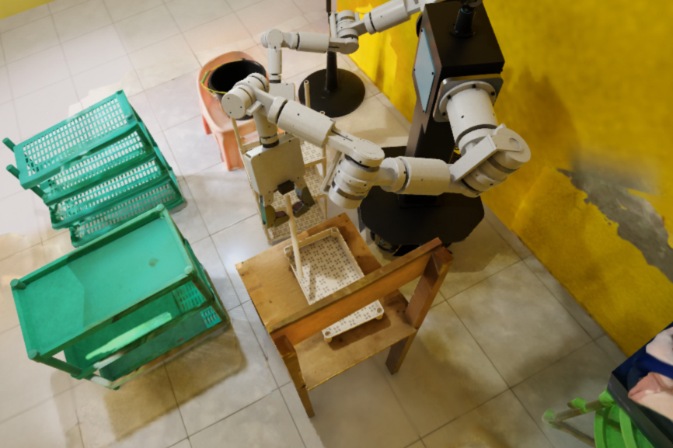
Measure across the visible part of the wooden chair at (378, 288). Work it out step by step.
Physical size ≈ 42.1 cm
Edge pixels: (272, 341), (450, 253)
Size in pixels = √((450 − 272)² + (341 − 253)²) = 199 px
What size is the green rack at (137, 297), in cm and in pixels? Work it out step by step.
Physical size ≈ 67.3 cm
Edge pixels: (27, 353), (202, 264)
Size in pixels = √((202 − 27)² + (353 − 264)²) = 196 px
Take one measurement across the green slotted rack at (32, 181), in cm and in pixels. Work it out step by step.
Physical size ≈ 60.7 cm
Edge pixels: (37, 195), (157, 144)
Size in pixels = √((157 − 37)² + (195 − 144)²) = 130 px
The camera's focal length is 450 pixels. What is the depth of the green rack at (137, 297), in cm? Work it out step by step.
Distance = focal length × physical size / size in pixels = 450 × 67.3 / 196 = 154.5 cm
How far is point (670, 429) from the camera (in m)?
1.07
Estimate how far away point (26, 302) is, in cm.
154.1
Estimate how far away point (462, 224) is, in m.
1.88
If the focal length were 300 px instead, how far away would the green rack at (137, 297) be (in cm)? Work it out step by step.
Distance = focal length × physical size / size in pixels = 300 × 67.3 / 196 = 103.0 cm
